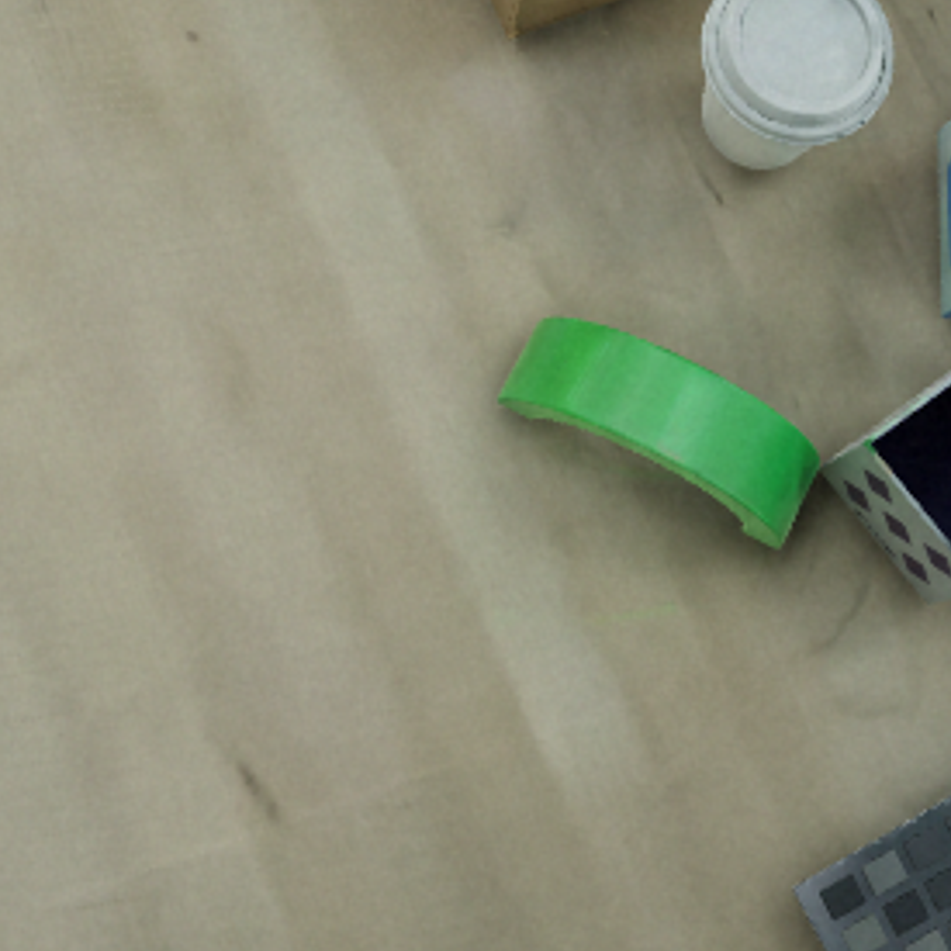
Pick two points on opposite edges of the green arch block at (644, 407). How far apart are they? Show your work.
Actual size ≈ 13.6 cm
Edge pixels: (525, 345), (805, 492)
Apparent size = sqrt((805 - 525)^2 + (492 - 345)^2) = 316 px
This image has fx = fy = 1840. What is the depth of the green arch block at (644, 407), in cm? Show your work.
Depth = focal length * actual size / apparent size = 1840 * 13.6 / 316 = 79.2 cm
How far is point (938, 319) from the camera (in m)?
0.85
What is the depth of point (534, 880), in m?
0.77
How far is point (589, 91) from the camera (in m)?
0.85
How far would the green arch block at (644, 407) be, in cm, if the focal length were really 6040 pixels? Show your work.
Depth = focal length * actual size / apparent size = 6040 * 13.6 / 316 = 259.9 cm
